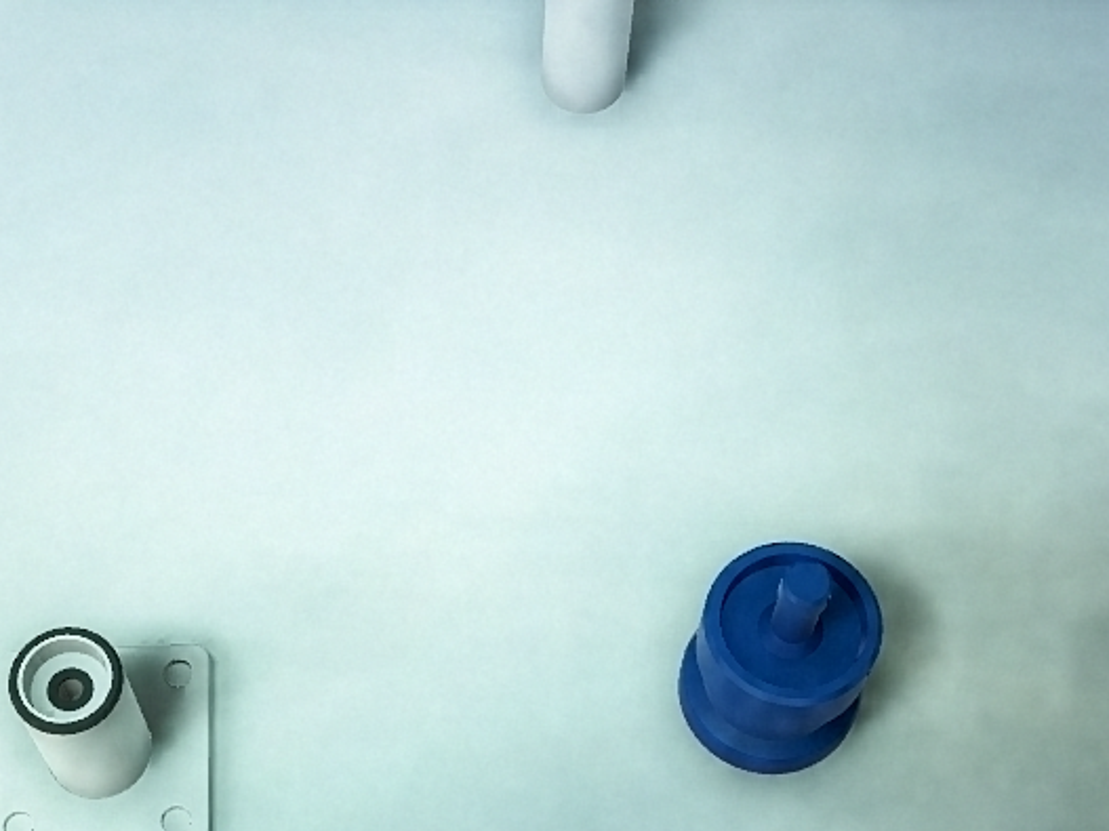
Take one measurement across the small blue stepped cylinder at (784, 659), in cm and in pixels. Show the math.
Actual size ≈ 1.3 cm
Opposite edges: (697, 629), (862, 686)
Size in pixels = √((862 − 697)² + (686 − 629)²) = 175 px
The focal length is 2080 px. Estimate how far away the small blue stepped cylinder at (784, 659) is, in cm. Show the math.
Depth = focal length × actual size / size in pixels = 2080 × 1.3 / 175 = 15.5 cm
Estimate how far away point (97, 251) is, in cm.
18.5
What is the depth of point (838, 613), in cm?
15.6
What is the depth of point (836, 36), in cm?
19.1
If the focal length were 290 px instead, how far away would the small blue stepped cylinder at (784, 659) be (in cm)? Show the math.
Depth = focal length × actual size / size in pixels = 290 × 1.3 / 175 = 2.2 cm
